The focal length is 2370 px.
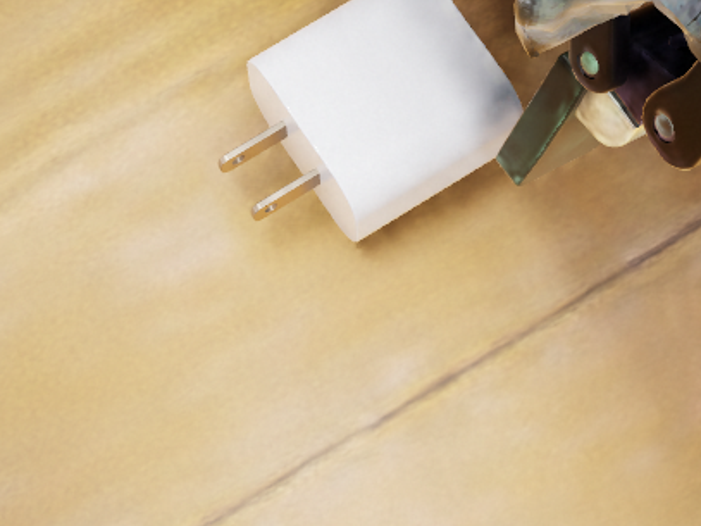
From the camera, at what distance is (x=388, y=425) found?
487 millimetres

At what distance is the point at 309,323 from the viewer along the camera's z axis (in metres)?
0.495

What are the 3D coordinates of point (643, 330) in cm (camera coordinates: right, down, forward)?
(6.1, 1.4, 49.3)

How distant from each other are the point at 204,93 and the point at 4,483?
94 mm

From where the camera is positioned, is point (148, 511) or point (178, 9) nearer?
point (148, 511)

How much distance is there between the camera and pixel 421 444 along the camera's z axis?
0.485 meters

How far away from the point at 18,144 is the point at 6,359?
0.158ft

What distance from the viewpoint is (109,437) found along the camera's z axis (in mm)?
487

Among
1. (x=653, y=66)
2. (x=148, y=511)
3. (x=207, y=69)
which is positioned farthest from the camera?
(x=207, y=69)

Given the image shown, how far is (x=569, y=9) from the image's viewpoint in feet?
0.912

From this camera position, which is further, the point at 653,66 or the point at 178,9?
the point at 178,9

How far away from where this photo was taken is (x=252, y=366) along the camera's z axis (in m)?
0.492

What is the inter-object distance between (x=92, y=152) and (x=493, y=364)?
97 mm

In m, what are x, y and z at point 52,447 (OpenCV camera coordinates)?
(-0.061, 0.038, 0.486)

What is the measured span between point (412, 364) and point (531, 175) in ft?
0.199

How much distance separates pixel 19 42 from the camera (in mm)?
517

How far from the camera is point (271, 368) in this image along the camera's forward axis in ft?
1.612

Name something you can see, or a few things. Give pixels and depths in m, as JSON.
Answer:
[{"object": "white charger block", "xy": [397, 142], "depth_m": 0.478}]
